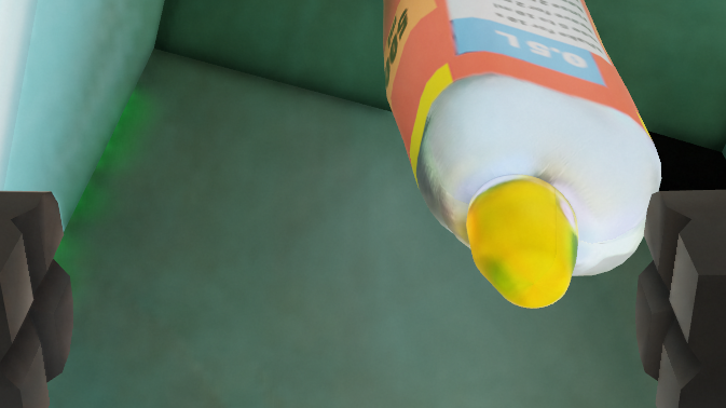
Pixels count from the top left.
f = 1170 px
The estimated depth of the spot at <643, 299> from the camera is 109 millimetres.
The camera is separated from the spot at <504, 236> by 310 millimetres.
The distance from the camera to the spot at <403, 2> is 425 millimetres.
